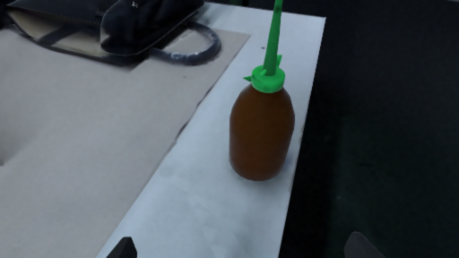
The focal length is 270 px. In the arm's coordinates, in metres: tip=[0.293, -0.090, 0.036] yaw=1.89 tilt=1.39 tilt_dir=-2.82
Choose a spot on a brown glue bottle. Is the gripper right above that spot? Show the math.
Brown glue bottle: at (268, 123)
Where the gripper would land: below the image
Gap right in the image ≈ 0.028 m
Gap up in the image ≈ 0.113 m
Image right, in the arm's axes = (cos(yaw), sin(yaw)) = (cos(1.89), sin(1.89)) = (-0.314, 0.949)
Image up, in the arm's axes = (-sin(yaw), cos(yaw)) = (-0.949, -0.314)
Move = gap right · image right + gap up · image up = 0.028 · (-0.314, 0.949) + 0.113 · (-0.949, -0.314) = (-0.116, -0.009) m
Target = tip + move = (0.293, -0.090) + (-0.116, -0.009) = (0.177, -0.099) m
Distance to move = √((-0.116)² + (-0.009)²) = 0.116 m
Lined up (within 0.02 m)? 0.116 ≥ 0.02, so no
